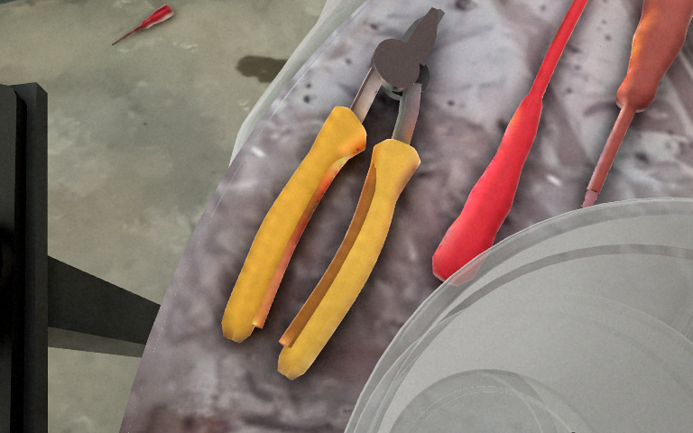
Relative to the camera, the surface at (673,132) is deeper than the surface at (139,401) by 5 centimetres.
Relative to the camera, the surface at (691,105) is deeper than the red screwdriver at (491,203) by 4 centimetres.
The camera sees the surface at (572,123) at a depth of 30 centimetres.
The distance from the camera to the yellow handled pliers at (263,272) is 26 centimetres.
